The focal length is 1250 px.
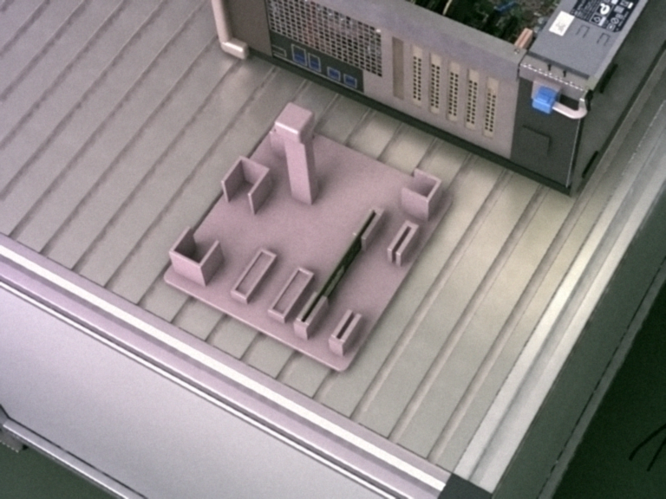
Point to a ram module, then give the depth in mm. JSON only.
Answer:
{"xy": [348, 257], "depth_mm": 1206}

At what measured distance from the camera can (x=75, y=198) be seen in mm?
1289

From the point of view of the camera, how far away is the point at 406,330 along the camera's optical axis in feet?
3.94

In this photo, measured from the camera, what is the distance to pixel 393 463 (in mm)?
1138

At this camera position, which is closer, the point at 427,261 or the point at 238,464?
the point at 427,261

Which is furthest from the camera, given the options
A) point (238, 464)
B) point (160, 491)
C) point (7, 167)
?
point (160, 491)

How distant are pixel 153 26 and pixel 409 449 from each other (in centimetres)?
57.5

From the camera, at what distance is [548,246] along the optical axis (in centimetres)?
123.2

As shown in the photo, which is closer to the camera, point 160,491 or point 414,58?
point 414,58

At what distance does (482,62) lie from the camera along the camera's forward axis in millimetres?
1155

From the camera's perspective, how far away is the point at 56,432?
5.924 ft

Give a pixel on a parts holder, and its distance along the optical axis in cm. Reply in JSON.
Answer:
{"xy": [235, 258], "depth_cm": 123.7}

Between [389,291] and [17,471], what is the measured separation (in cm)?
101.8

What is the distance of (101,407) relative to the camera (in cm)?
153.8

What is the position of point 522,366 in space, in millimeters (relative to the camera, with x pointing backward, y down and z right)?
(-1168, 109, 177)

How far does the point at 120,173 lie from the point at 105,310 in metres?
0.15

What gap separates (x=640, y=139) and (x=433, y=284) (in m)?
0.27

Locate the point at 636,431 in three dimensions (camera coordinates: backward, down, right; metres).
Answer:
(-1.995, 0.290, 0.482)

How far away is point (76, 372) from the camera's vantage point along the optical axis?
57.58 inches
